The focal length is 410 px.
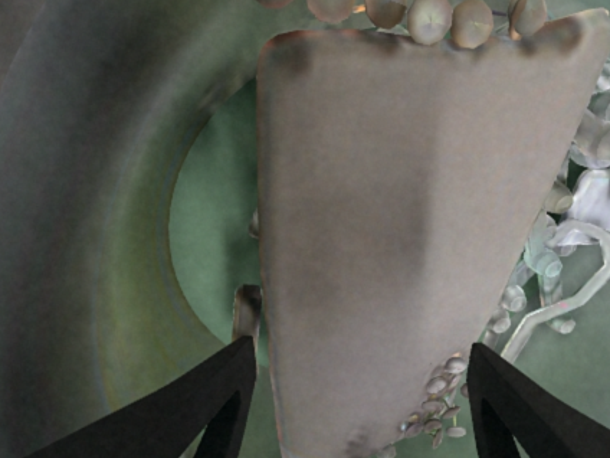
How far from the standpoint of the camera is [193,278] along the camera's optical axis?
0.20 metres

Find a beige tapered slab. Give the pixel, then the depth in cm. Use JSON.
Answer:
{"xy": [356, 120], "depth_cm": 9.8}

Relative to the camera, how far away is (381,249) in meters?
0.13

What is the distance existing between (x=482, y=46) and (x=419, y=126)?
0.080 feet

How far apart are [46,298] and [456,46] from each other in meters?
0.10

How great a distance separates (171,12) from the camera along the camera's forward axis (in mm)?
76

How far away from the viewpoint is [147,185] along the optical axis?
0.513 ft

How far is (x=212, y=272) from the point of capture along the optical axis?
19.7cm

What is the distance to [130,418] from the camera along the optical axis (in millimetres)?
72

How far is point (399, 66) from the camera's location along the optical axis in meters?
0.09

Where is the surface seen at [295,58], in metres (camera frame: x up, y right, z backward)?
(0.036, -0.001, -0.089)

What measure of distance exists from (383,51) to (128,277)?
0.12m

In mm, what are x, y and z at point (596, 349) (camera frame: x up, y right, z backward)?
(-68, 165, -206)

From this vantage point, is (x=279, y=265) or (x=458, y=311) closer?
(x=279, y=265)

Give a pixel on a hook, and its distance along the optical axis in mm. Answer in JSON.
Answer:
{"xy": [607, 271], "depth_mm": 191}

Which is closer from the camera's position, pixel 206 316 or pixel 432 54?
pixel 432 54

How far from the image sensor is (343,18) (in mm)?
86

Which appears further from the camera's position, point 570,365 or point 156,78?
point 570,365

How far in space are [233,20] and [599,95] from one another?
0.15 m
